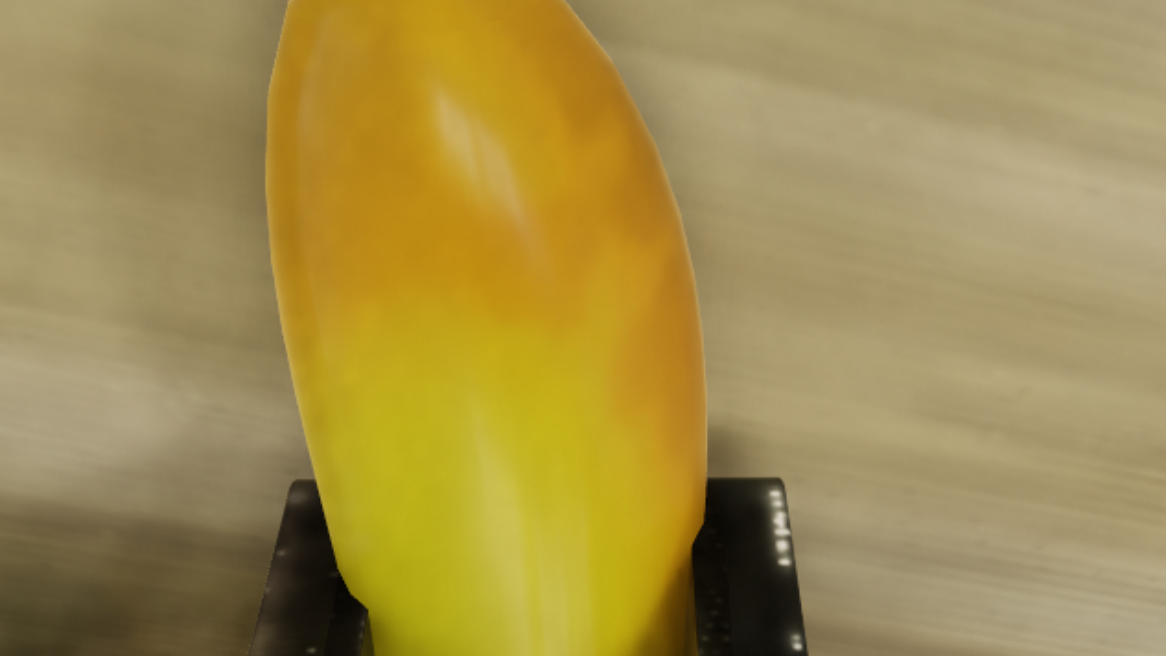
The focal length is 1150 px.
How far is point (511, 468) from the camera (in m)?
0.06
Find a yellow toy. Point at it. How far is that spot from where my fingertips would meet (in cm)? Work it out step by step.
Where the fingertips would meet: at (541, 555), depth ≈ 9.5 cm
Yellow toy: at (422, 89), depth ≈ 5.4 cm
Forward = object depth - fingertip depth = 5.4 - 9.5 = -4.1 cm
Right of the fingertips ≈ -0.4 cm
Down from the fingertips ≈ -2.4 cm
Distance = √(forward² + right² + down²) = √((-4.1)² + (-0.4)² + (-2.4)²) = 4.8 cm
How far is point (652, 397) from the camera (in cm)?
6.8
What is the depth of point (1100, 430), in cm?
10.8
